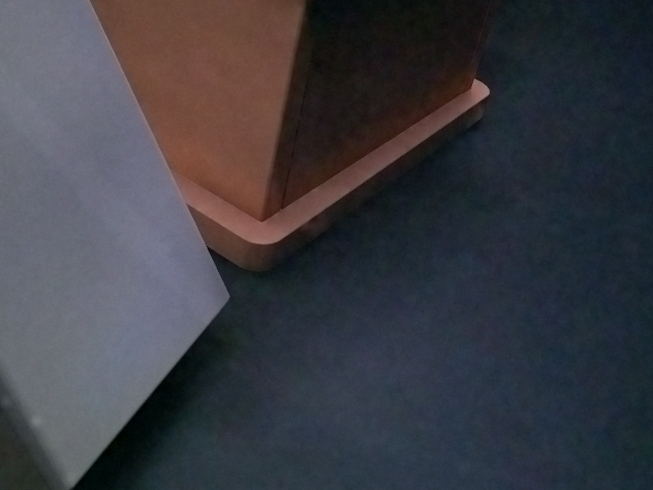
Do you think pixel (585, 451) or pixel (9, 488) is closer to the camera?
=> pixel (9, 488)
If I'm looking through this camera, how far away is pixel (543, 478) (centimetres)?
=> 26.2 centimeters
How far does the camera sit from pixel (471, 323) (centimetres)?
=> 30.7 centimeters
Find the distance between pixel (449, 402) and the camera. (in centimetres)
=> 27.8 centimeters
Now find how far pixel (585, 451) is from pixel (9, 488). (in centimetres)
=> 15.0 centimeters
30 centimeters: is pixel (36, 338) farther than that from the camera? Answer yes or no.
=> no
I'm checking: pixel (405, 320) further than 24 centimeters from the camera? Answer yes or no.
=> yes
